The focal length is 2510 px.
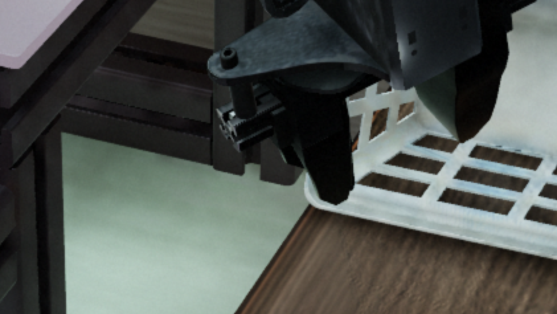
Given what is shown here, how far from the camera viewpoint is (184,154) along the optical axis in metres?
1.145

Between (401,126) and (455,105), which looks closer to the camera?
(455,105)

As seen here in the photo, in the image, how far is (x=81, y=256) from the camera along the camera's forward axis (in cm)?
108.4

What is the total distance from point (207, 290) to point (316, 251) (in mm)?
207

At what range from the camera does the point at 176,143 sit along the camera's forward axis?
1144 mm

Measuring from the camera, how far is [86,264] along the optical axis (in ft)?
3.540

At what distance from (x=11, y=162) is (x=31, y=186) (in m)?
0.021

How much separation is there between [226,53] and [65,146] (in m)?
0.496

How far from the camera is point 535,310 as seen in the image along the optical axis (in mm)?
836

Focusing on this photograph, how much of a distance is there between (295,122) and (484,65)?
2.34 inches

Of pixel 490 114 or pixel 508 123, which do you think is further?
pixel 508 123

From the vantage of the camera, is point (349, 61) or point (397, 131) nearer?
point (349, 61)

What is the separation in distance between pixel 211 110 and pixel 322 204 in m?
0.257

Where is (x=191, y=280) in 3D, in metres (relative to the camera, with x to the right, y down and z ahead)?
(-0.037, 0.052, 1.071)

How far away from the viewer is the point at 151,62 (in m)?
1.145

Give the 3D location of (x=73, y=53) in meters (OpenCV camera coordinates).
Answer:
(-0.070, -0.035, 0.857)

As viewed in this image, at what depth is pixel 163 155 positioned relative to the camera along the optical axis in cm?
115.3

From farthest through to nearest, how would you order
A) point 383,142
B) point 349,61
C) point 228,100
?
point 228,100, point 383,142, point 349,61

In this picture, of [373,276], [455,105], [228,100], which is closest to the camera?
[455,105]

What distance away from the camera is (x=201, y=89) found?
112.6 centimetres

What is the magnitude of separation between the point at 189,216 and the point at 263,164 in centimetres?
4.5

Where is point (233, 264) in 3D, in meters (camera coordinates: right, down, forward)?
(-0.019, 0.046, 1.081)

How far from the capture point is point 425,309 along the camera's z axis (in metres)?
0.836
